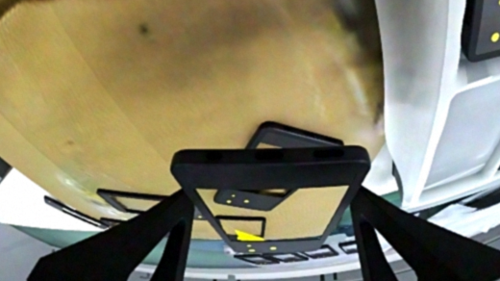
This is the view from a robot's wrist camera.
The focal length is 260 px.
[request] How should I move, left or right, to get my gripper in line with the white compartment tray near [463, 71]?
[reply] Right
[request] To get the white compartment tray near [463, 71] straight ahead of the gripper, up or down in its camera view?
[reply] Up
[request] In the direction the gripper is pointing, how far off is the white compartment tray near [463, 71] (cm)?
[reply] 1.6 cm
